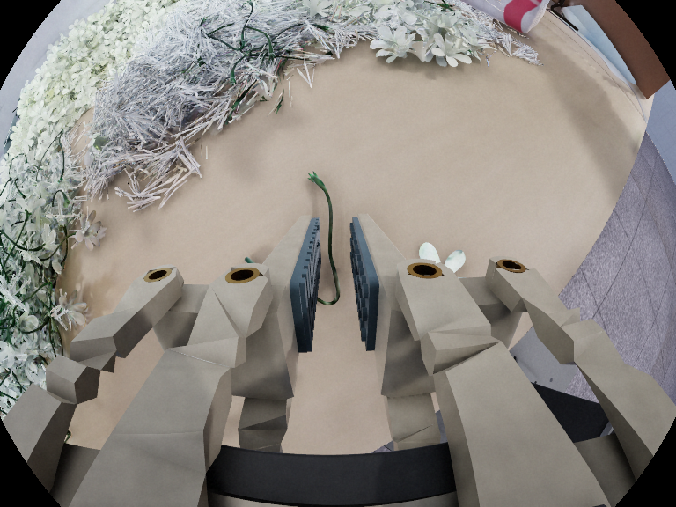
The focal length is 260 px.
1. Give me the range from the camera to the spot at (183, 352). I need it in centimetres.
2.4
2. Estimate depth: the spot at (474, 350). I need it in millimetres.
24
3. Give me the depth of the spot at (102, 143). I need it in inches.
5.0
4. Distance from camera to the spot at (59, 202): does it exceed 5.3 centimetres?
Yep
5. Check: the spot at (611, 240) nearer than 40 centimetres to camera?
Nope
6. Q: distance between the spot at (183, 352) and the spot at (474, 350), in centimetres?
3.2
